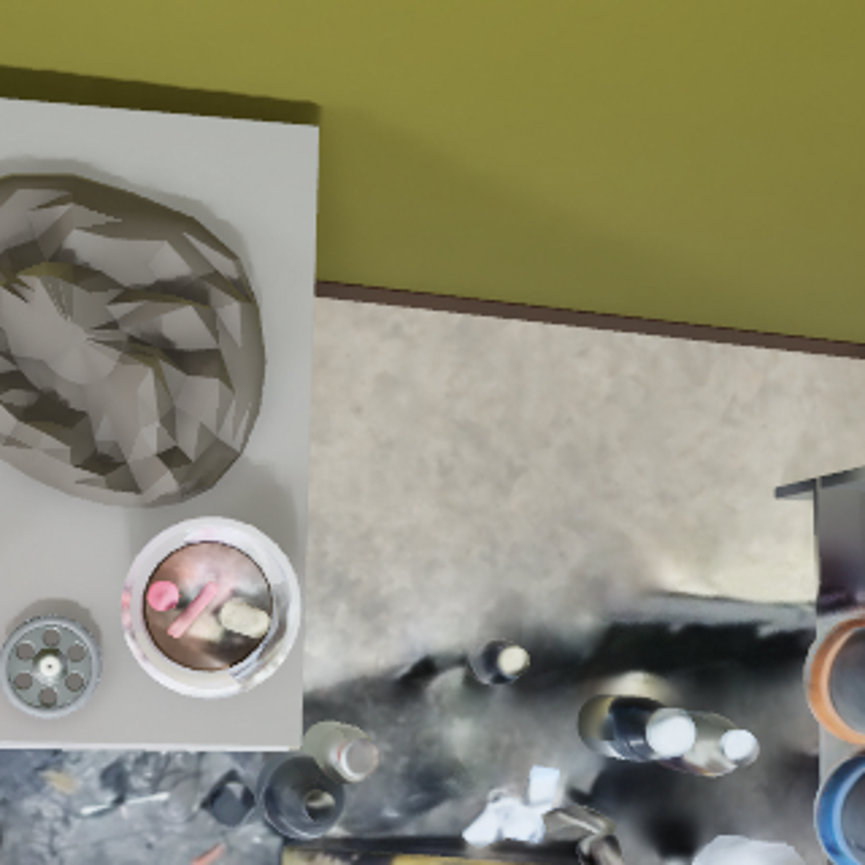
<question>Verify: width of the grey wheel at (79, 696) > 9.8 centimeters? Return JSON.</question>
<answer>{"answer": false}</answer>
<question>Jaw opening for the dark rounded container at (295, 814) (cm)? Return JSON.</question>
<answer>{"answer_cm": 6.1}</answer>
